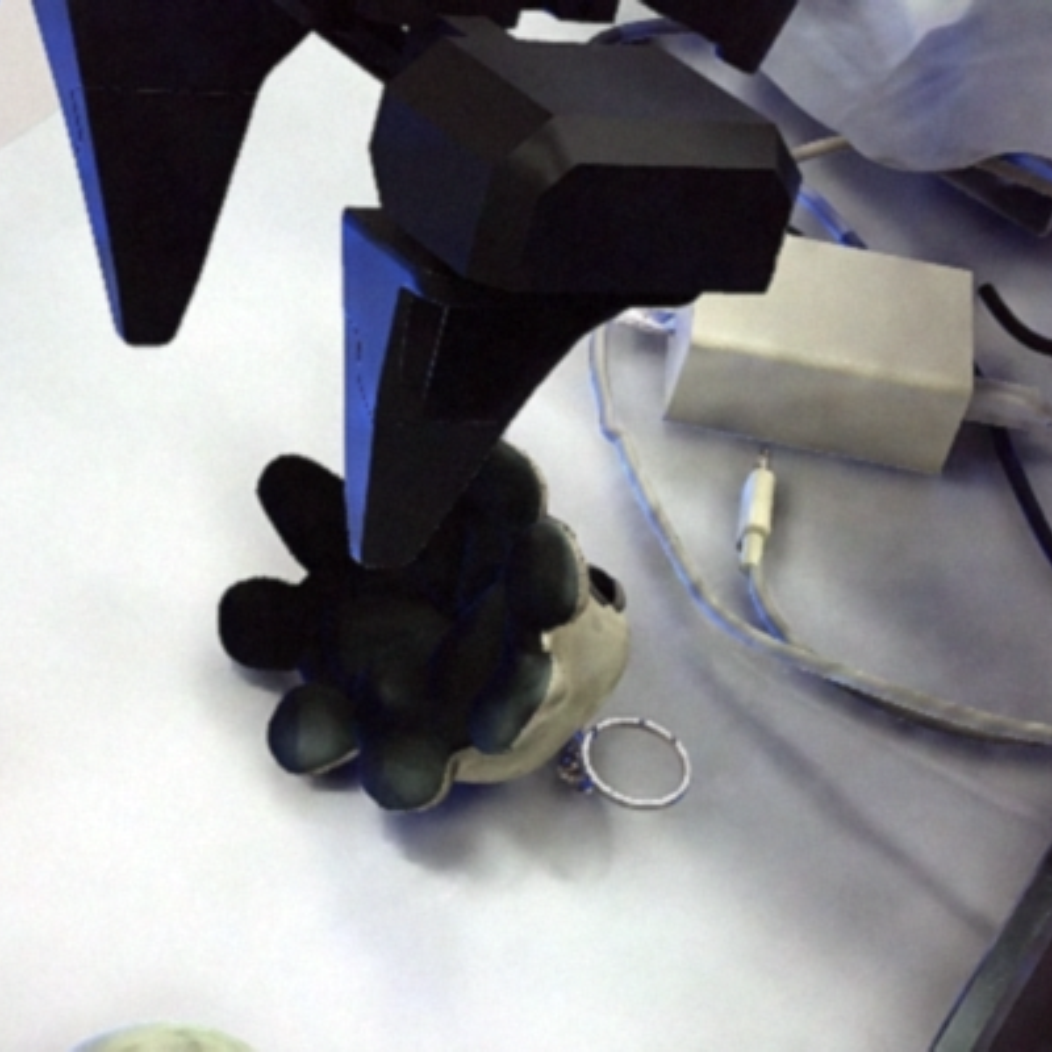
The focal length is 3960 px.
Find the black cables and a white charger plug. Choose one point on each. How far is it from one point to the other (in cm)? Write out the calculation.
Black cables: at (1024, 495), depth ≈ 93.4 cm
White charger plug: at (850, 358), depth ≈ 91.6 cm
Difference across the image ≈ 5.3 cm
Depth difference = 93.4 − 91.6 = 1.8 cm
Straight-line distance = √(difference across the image² + depth difference²) = √(5.3² + 1.8²) = 5.6 cm
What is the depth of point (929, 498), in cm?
93.3
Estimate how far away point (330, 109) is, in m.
0.985
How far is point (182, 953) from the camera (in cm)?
80.6
